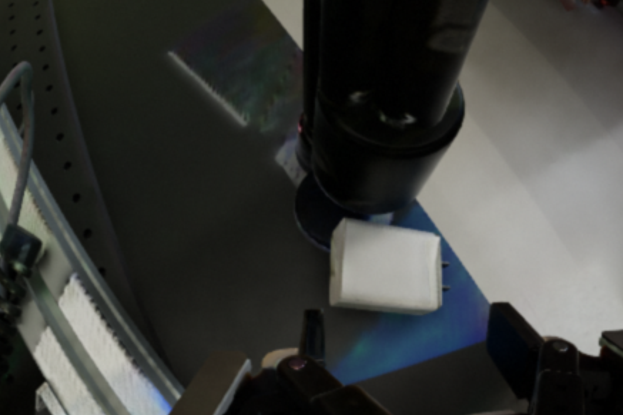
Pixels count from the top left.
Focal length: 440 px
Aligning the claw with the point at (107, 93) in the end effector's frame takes 18.0 cm to the left and 10.7 cm up.
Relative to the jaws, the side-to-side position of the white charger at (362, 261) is 1.5 cm to the left.
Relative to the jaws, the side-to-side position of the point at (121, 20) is 19.1 cm to the left.
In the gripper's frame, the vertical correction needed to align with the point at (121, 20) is 17.0 cm up.
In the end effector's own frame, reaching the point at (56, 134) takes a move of 19.9 cm to the left, 8.2 cm up and 9.2 cm forward.
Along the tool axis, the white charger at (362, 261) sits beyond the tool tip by 2.6 cm.
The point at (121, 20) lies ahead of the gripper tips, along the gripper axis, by 17.7 cm.
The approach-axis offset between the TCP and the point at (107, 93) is 13.1 cm.
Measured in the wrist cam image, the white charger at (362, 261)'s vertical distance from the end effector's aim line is 1.8 cm up.
